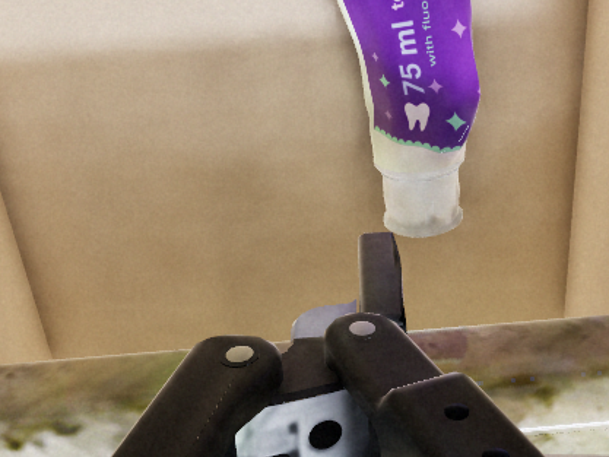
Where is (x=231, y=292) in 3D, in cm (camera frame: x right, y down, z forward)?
(-3.2, 2.8, 35.8)

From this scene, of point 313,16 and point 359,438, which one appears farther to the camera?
point 313,16

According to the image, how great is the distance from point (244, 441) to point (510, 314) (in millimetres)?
267

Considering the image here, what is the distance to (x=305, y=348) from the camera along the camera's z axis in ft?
0.43

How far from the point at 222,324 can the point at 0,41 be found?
5.90 inches

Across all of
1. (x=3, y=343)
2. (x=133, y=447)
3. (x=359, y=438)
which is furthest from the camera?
(x=3, y=343)

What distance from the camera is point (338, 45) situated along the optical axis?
29.9 centimetres

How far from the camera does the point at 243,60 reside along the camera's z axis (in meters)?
0.30

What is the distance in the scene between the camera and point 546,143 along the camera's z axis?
0.32 m

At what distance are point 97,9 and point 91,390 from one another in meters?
0.14

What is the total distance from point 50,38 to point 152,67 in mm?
38

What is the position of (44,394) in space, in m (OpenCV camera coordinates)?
(-0.069, 0.044, 0.221)

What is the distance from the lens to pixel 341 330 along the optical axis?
0.12m

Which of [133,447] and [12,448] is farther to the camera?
[12,448]

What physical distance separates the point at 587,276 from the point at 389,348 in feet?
0.75

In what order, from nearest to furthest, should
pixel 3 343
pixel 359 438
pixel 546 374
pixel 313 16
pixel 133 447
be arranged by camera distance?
pixel 133 447
pixel 359 438
pixel 546 374
pixel 313 16
pixel 3 343

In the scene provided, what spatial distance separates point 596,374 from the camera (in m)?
0.21

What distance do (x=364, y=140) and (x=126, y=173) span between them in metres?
0.10

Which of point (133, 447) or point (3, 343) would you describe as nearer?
point (133, 447)

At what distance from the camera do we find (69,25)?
0.969ft

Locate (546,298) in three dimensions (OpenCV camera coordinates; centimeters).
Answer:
(10.8, 3.1, 36.0)

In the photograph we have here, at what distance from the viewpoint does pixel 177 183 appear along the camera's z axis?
0.33 m

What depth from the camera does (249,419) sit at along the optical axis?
0.370ft
